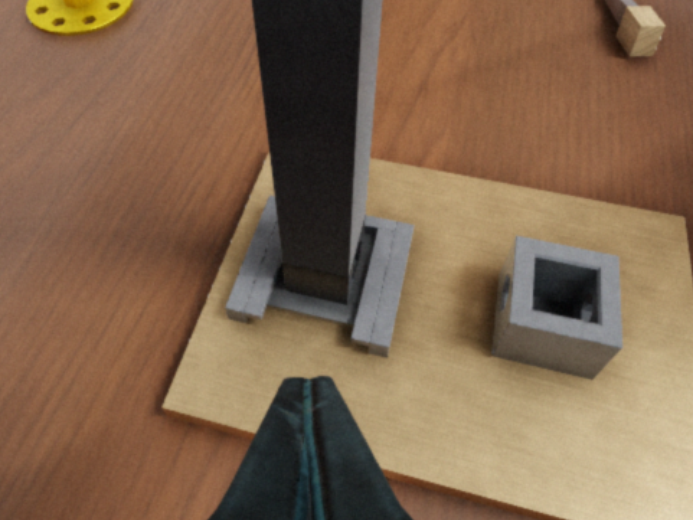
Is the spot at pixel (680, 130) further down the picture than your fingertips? No.
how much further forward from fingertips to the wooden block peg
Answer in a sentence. Depth-wise, along the approach, the wooden block peg lies in front of the fingers by 28.1 centimetres.
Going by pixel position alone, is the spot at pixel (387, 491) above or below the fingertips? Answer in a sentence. The spot at pixel (387, 491) appears below the fingertips in the photo.
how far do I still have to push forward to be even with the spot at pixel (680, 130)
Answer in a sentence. Looking down the gripper's axis, the fingertips are behind the spot at pixel (680, 130) by 23.5 centimetres.
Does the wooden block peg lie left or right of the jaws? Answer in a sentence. The lateral correction needed for the wooden block peg is to the right.
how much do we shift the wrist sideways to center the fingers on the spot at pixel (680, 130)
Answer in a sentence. Measured sideways from the fingers, the position of the spot at pixel (680, 130) is 19.8 centimetres right.
